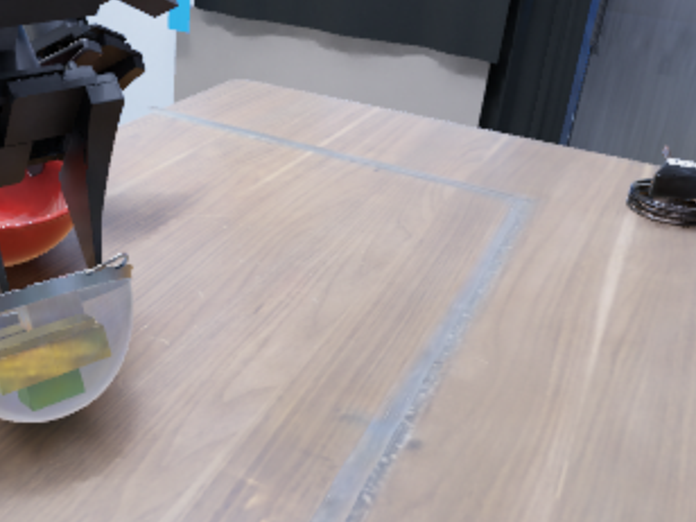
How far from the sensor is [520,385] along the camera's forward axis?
1.953ft

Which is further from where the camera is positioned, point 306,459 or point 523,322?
point 523,322

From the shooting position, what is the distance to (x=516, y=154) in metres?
1.048

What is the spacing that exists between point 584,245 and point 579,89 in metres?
1.499

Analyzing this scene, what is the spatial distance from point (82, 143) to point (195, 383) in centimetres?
17.0

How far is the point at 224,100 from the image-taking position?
3.678 feet

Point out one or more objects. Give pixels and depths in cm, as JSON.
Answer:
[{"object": "strainer", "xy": [3, 340], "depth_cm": 42.3}]

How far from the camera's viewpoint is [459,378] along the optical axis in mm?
593

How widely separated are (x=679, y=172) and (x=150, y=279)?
1.789 feet

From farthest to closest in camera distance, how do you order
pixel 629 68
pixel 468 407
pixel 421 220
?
pixel 629 68 → pixel 421 220 → pixel 468 407

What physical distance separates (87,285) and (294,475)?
156mm

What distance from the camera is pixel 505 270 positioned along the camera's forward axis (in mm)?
755

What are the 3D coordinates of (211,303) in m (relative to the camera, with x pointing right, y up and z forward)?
(-0.103, -0.032, 0.639)

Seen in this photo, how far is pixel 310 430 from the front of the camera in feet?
1.704

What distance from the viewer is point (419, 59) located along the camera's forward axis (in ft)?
7.427

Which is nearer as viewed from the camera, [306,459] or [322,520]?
[322,520]

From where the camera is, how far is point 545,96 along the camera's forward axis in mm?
2210

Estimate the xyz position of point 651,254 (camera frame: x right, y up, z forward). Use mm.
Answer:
(278, 7, 824)
